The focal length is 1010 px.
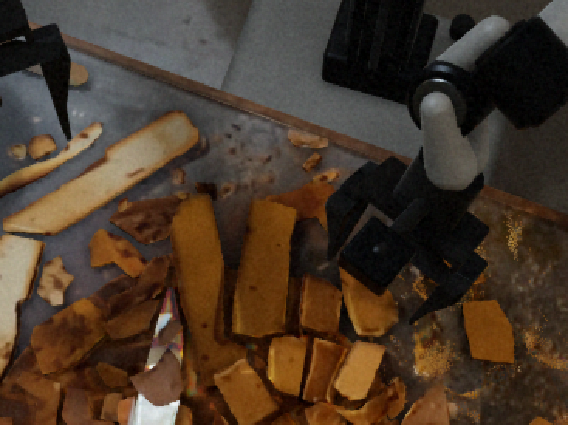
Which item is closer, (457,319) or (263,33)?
(457,319)

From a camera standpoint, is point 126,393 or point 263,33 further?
point 263,33

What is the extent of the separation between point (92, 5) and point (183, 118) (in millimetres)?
1053

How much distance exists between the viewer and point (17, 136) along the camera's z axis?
0.950 metres

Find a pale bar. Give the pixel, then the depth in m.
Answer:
[78, 192], 0.926 m

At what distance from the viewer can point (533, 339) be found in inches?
35.07

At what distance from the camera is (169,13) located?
1.919 m

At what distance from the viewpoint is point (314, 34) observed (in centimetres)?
167.7

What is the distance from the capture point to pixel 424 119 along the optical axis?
2.349 feet

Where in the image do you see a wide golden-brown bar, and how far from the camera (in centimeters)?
[262,289], 87.5 centimeters

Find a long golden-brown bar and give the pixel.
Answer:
(195, 221)

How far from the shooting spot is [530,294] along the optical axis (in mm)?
904

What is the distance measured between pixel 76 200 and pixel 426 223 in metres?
0.335

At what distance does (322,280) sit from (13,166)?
30.7cm

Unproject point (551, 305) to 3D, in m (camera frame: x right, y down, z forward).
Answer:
(0.242, 0.084, 0.901)

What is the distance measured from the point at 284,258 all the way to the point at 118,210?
0.158 meters

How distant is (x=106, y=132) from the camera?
0.953 m

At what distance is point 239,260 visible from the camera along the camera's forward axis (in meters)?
0.912

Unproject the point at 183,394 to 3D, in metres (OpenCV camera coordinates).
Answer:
(-0.083, 0.151, 0.836)

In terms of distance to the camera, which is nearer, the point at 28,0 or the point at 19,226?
the point at 19,226
